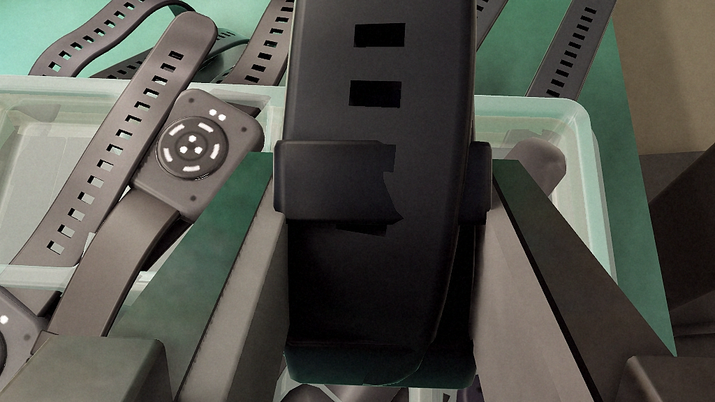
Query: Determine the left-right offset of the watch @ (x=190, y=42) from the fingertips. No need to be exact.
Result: 7 cm left
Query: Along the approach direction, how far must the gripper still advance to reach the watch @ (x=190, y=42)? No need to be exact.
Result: approx. 16 cm
